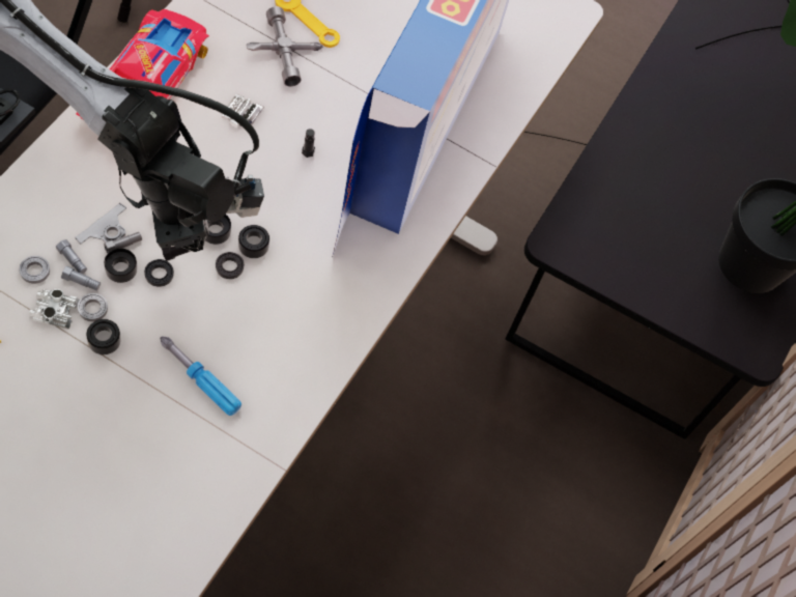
viewer distance to the grey washer at (82, 312):
1.7m.
the blue toy packaging box at (392, 148) z-depth:
1.6m.
